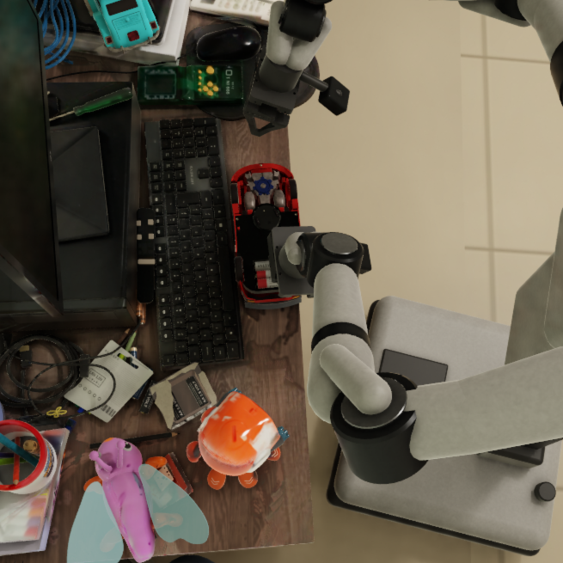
Depth-wise, which is further back, the spot at pixel (149, 326) or the spot at pixel (492, 145)?
Answer:
spot at pixel (492, 145)
I want to know how far the spot at pixel (335, 535) is from the camera. (Unit: feet) Number only.
Answer:
6.4
Camera distance of the black keyboard seen at (187, 278) (feet)? Number only.
Answer:
4.3
Is it the case that the black monitor seen at (9, 223) is closer to the camera than the pink insect toy seen at (106, 502)?
Answer:
Yes.
How far off is the teal toy car seen at (120, 31) from whoever took this picture (feet)? Number only.
Answer:
4.4
Between the spot at pixel (339, 546) and the spot at pixel (4, 354), which is at greater depth?
Answer:
spot at pixel (339, 546)
